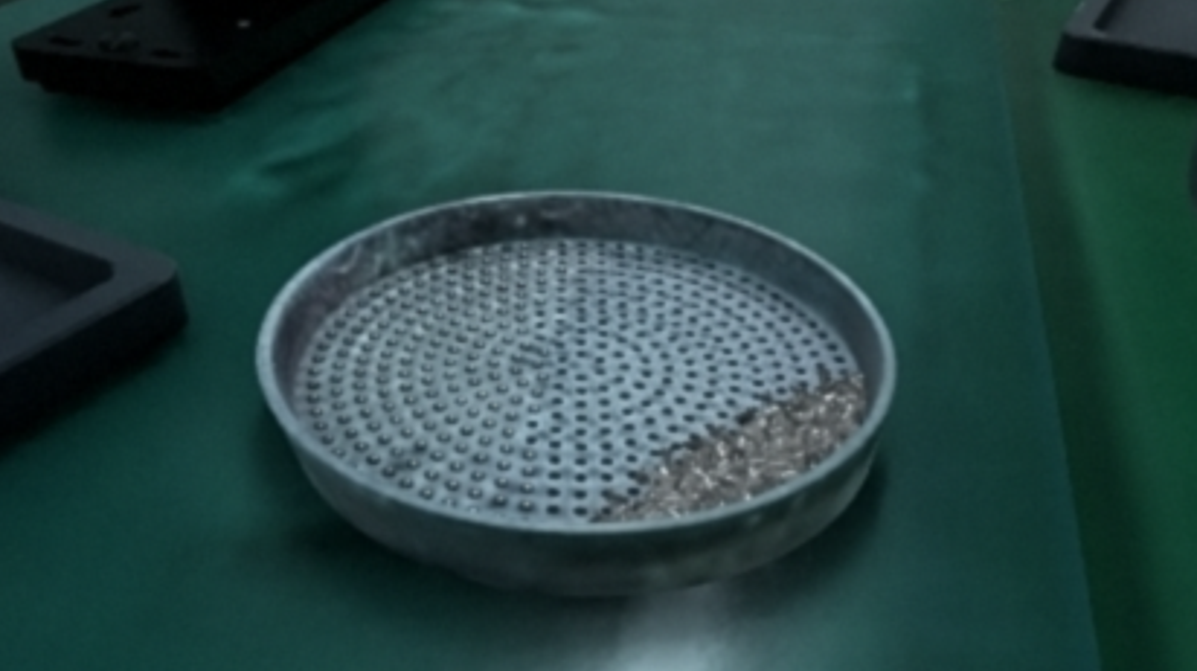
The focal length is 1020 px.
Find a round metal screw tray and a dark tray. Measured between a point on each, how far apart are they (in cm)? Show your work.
Round metal screw tray: at (658, 329), depth ≈ 21.1 cm
Dark tray: at (13, 323), depth ≈ 21.2 cm
Offset in the image plane ≈ 13.4 cm
Depth offset = 21.2 - 21.1 = 0.1 cm
Total distance = √(offset in the image plane² + depth offset²) = √(13.4² + 0.1²) = 13.4 cm
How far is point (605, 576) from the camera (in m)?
0.156
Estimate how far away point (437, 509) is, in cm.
15.1
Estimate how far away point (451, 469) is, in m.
0.174
